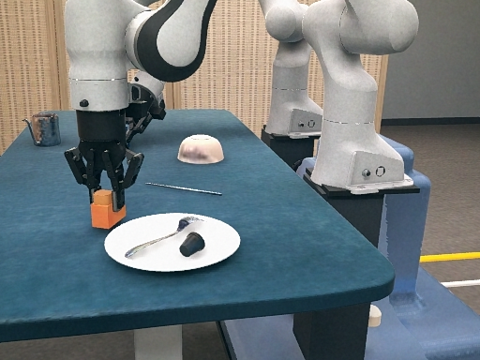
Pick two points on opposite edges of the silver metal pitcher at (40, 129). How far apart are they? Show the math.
True size: about 7.9 cm
Opposite edges: (30, 131), (59, 128)
Size in the image = sqrt((59 - 30)^2 + (131 - 128)^2) = 29 px
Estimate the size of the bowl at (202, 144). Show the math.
True size: about 10.8 cm
Opposite edges: (179, 149), (222, 149)
Size in the image = 222 - 179 = 43 px
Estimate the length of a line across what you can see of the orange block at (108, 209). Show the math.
True size: about 6.3 cm
Opposite edges: (108, 190), (108, 228)
Size in the image = 228 - 190 = 38 px
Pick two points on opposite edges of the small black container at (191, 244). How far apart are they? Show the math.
True size: about 3.9 cm
Opposite edges: (182, 254), (200, 236)
Size in the image = sqrt((200 - 182)^2 + (254 - 236)^2) = 25 px
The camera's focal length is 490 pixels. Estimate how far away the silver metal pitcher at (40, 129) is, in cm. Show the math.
Depth = focal length * true size / size in the image = 490 * 7.9 / 29 = 133.5 cm
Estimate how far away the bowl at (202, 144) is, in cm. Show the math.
Depth = focal length * true size / size in the image = 490 * 10.8 / 43 = 123.1 cm
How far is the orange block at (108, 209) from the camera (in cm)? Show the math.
Depth = focal length * true size / size in the image = 490 * 6.3 / 38 = 81.2 cm
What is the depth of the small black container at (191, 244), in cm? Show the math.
Depth = focal length * true size / size in the image = 490 * 3.9 / 25 = 76.4 cm
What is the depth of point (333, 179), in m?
1.052
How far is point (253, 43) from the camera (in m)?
2.259
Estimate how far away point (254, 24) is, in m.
2.234
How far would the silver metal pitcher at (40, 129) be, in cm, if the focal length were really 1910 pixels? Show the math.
Depth = focal length * true size / size in the image = 1910 * 7.9 / 29 = 520.3 cm
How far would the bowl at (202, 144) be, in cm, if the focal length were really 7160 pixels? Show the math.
Depth = focal length * true size / size in the image = 7160 * 10.8 / 43 = 1798.3 cm
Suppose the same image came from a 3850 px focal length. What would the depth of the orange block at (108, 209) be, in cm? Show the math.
Depth = focal length * true size / size in the image = 3850 * 6.3 / 38 = 638.3 cm
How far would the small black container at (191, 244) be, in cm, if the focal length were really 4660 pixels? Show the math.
Depth = focal length * true size / size in the image = 4660 * 3.9 / 25 = 727.0 cm
